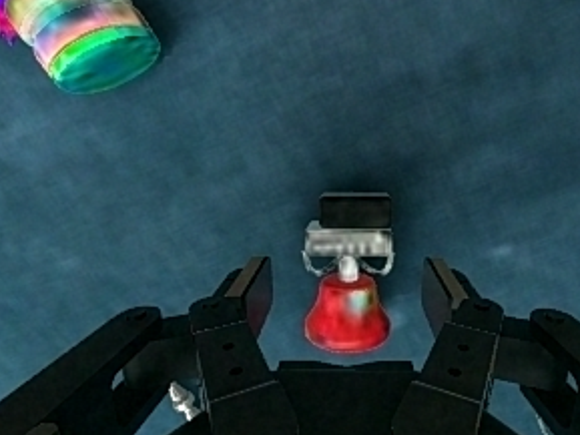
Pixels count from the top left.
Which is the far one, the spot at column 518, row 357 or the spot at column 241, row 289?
the spot at column 241, row 289

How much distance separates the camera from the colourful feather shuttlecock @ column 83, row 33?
~13.4 cm

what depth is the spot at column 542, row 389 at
~9.1 cm

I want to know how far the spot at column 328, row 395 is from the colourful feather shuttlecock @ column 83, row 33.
~13.3 cm

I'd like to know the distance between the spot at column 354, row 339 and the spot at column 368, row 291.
~2.1 cm

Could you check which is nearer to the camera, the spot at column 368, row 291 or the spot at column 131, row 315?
the spot at column 131, row 315

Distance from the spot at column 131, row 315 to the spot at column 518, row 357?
~10.5 cm

